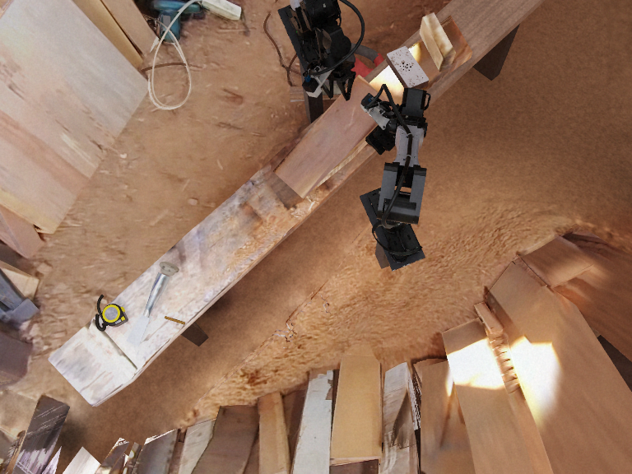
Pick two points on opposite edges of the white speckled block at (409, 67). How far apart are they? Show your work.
Real size ≈ 6.9 cm
Opposite edges: (396, 76), (418, 62)
Size in the image = √((418 − 396)² + (76 − 62)²) = 26 px
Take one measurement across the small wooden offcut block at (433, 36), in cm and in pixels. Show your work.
Real size ≈ 16.0 cm
Opposite edges: (423, 16), (450, 67)
Size in the image = √((450 − 423)² + (67 − 16)²) = 58 px
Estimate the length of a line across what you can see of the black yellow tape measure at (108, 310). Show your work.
Real size ≈ 7.1 cm
Opposite edges: (95, 315), (122, 306)
Size in the image = √((122 − 95)² + (315 − 306)²) = 28 px
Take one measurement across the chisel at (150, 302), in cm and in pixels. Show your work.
Real size ≈ 19.9 cm
Opposite edges: (132, 343), (164, 274)
Size in the image = √((164 − 132)² + (343 − 274)²) = 76 px
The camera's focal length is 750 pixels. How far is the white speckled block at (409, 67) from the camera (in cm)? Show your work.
Depth = focal length × real size / size in the image = 750 × 6.9 / 26 = 199.0 cm
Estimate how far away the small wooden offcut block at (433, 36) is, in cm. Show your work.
Depth = focal length × real size / size in the image = 750 × 16.0 / 58 = 206.9 cm
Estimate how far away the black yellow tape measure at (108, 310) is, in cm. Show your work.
Depth = focal length × real size / size in the image = 750 × 7.1 / 28 = 190.2 cm
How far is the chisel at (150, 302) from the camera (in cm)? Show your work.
Depth = focal length × real size / size in the image = 750 × 19.9 / 76 = 196.4 cm
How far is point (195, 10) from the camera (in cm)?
275.6
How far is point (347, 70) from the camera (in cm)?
197.0
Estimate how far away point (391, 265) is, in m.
1.971
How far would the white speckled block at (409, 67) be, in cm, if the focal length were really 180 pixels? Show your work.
Depth = focal length × real size / size in the image = 180 × 6.9 / 26 = 47.8 cm
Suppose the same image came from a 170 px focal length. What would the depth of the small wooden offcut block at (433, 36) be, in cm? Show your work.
Depth = focal length × real size / size in the image = 170 × 16.0 / 58 = 46.9 cm
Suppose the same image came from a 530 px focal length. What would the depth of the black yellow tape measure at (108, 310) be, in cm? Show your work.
Depth = focal length × real size / size in the image = 530 × 7.1 / 28 = 134.4 cm
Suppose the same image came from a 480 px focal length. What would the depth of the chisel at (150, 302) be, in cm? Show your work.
Depth = focal length × real size / size in the image = 480 × 19.9 / 76 = 125.7 cm
